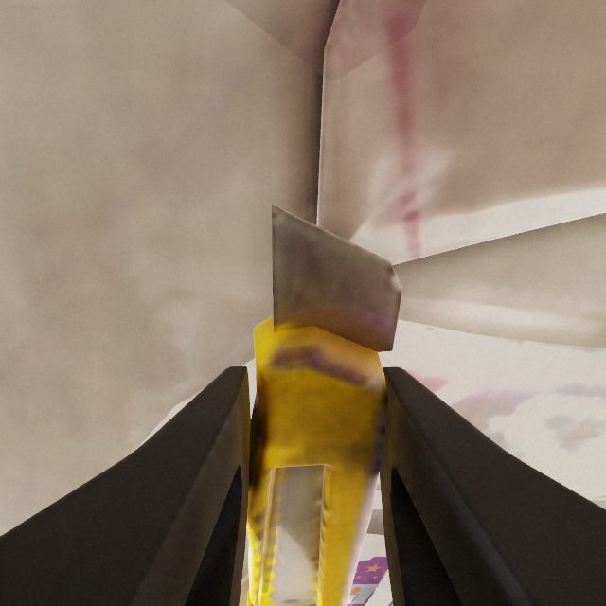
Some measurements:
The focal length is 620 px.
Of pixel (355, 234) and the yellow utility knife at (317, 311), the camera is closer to the yellow utility knife at (317, 311).
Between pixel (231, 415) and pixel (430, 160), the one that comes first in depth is pixel (231, 415).
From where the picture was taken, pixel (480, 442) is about 62mm away.
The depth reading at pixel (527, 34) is 94mm.
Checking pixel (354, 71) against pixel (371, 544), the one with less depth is pixel (354, 71).
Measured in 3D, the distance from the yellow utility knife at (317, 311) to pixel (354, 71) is 39mm.
